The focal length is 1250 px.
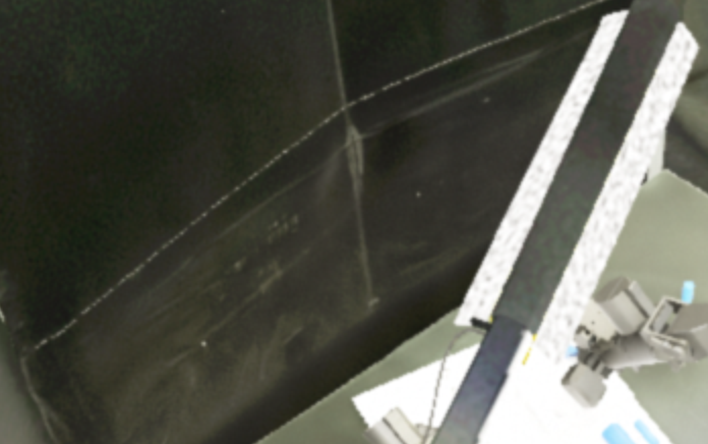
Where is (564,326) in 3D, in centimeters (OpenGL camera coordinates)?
(19.4, -9.7, -115.1)

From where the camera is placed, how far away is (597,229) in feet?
3.848

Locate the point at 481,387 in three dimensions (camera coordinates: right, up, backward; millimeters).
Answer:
(111, -145, -1092)

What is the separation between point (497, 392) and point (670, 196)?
1.269 m

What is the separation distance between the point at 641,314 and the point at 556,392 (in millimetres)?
269

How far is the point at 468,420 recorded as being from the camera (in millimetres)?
1082

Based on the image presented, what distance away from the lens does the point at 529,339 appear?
1.120m

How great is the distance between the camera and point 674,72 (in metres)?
1.237

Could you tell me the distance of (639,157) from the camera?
1.209 m

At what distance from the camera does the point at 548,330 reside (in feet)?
3.727

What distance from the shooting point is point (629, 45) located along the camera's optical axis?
1.207m

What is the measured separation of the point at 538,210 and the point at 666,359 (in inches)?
25.67

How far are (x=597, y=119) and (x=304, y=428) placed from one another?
926mm

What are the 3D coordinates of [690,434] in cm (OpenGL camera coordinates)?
(51.0, -32.2, -188.4)

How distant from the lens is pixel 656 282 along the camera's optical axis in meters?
2.117

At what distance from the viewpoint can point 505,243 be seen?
1198 mm

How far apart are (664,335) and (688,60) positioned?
548 mm
